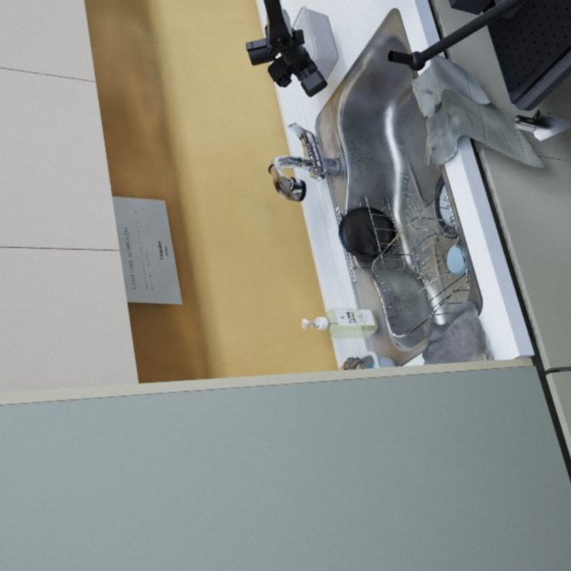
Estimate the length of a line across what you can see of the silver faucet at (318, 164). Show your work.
Actual size ≈ 11.5 cm
Edge pixels: (302, 151), (334, 177)
Size in the image = √((334 − 302)² + (177 − 151)²) = 41 px
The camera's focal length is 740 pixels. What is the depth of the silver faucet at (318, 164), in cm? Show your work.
Depth = focal length × actual size / size in the image = 740 × 11.5 / 41 = 207.6 cm
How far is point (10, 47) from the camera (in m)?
1.535
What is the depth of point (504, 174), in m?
1.711
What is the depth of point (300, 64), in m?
1.904
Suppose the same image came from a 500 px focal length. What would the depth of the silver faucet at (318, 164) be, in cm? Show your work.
Depth = focal length × actual size / size in the image = 500 × 11.5 / 41 = 140.2 cm
